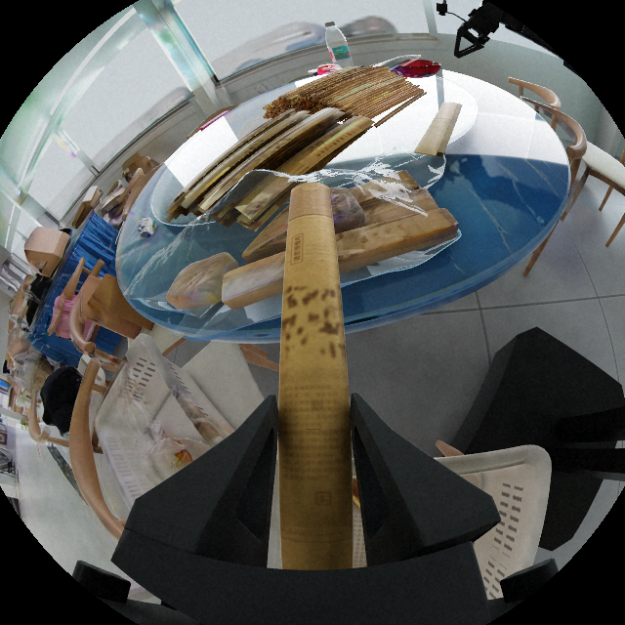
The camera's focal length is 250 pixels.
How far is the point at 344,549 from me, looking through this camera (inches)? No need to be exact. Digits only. 3
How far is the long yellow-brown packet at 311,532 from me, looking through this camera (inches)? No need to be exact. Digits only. 3
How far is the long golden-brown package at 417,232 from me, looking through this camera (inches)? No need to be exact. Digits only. 9
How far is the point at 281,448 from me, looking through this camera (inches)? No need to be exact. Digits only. 4
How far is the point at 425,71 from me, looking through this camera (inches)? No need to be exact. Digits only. 17
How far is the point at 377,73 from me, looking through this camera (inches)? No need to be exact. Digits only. 15
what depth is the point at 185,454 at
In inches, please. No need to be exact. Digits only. 19
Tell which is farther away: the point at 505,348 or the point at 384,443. point at 505,348
